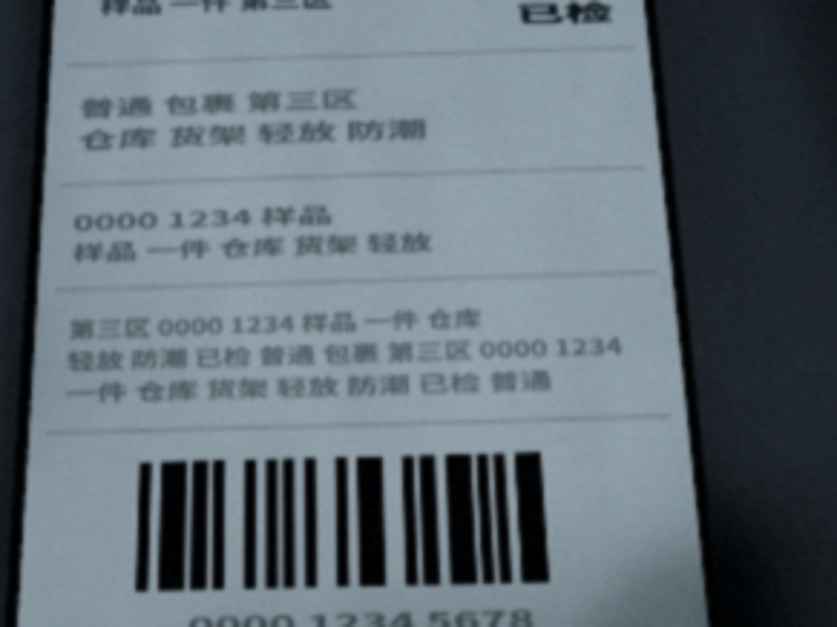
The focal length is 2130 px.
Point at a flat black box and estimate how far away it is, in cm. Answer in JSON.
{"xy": [355, 53], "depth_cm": 26.5}
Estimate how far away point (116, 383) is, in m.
0.245
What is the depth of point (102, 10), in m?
0.270
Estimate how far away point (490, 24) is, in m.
0.266
